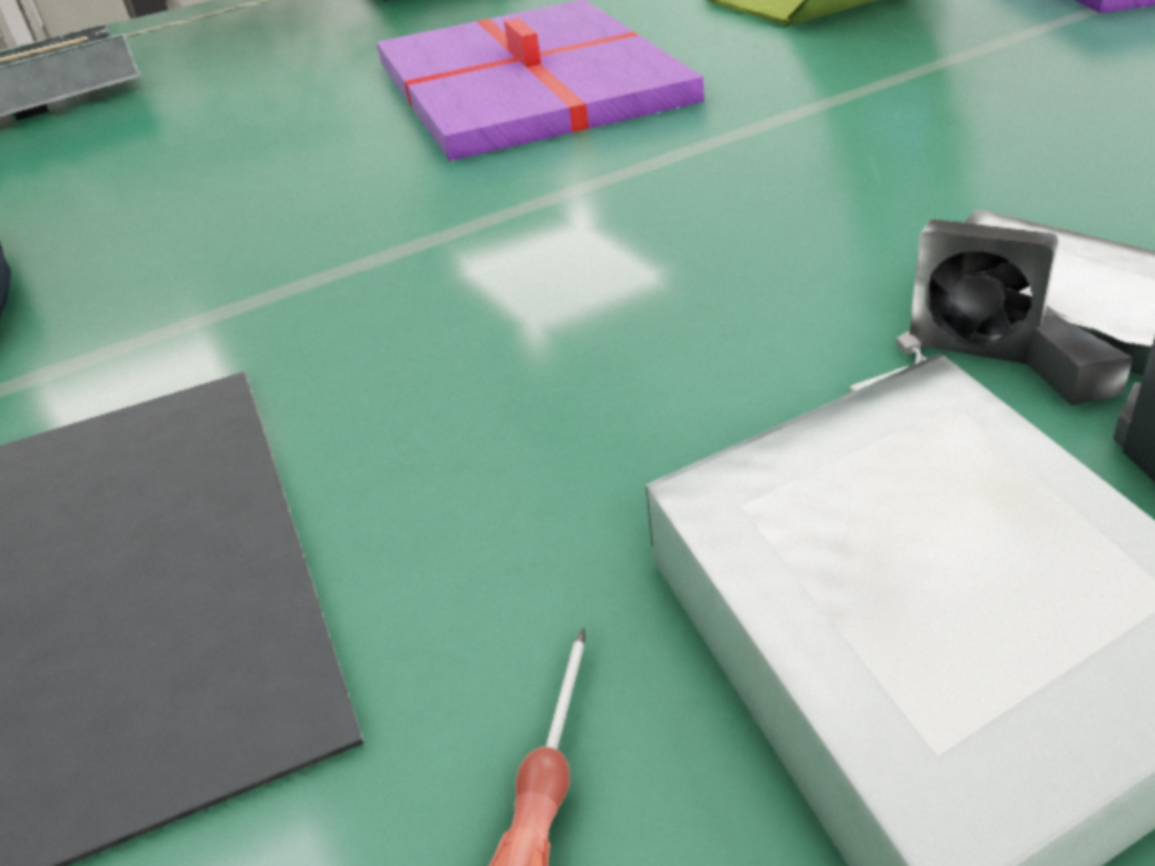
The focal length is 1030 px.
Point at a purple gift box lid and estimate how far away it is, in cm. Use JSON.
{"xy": [447, 78], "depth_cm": 88.2}
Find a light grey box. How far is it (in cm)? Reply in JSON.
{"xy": [863, 568], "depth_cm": 35.2}
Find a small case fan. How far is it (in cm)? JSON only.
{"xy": [961, 289], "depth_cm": 50.1}
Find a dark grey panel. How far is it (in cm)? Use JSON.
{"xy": [90, 573], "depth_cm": 45.0}
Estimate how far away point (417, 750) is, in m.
0.364
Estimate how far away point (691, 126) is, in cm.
79.6
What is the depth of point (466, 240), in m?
0.680
